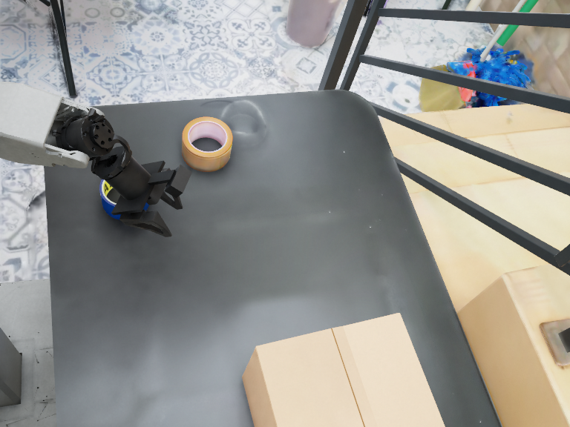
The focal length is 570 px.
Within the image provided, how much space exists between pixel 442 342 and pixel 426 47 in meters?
1.817

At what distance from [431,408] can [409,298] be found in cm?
30.5

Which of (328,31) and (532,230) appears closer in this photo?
(532,230)

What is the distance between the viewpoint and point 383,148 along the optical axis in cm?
128.0

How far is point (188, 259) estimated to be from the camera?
1062mm

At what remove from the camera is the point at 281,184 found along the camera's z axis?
118.2cm

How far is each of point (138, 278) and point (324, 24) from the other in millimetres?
1607

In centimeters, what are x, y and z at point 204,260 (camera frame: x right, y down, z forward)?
(-15.1, 8.8, 106.6)

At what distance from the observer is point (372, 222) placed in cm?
117.6

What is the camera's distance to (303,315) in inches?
41.23

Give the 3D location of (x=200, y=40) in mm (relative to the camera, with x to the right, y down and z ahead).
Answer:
(-349, -711, 2334)

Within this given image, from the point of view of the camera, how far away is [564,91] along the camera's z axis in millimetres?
2328

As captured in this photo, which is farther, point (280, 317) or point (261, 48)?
point (261, 48)

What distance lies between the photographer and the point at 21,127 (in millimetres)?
806

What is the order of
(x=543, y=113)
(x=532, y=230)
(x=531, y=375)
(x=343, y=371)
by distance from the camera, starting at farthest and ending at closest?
(x=543, y=113)
(x=532, y=230)
(x=531, y=375)
(x=343, y=371)

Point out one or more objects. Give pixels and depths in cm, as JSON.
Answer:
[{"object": "orange tape roll", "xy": [208, 129], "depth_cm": 118.3}]

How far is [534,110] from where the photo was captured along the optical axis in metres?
2.152

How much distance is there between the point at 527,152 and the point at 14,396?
1541 mm
